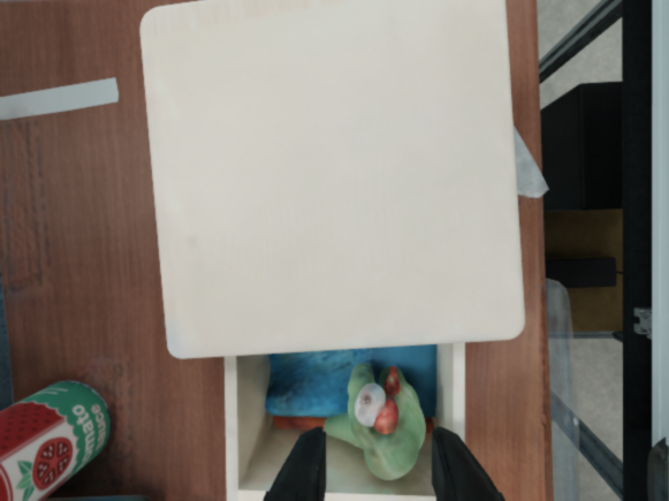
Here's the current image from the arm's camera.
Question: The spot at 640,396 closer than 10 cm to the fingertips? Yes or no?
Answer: no

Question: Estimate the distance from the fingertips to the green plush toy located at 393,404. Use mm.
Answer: Roughly 19 mm.

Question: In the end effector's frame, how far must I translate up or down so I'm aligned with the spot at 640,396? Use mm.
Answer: 42 mm down.

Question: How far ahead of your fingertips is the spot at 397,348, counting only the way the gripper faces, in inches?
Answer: 1.9 in forward.

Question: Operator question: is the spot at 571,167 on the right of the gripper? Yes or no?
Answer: yes

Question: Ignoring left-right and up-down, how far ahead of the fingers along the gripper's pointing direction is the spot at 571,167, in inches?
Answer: Approx. 11.9 in.

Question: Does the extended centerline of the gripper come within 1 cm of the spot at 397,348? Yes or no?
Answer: no

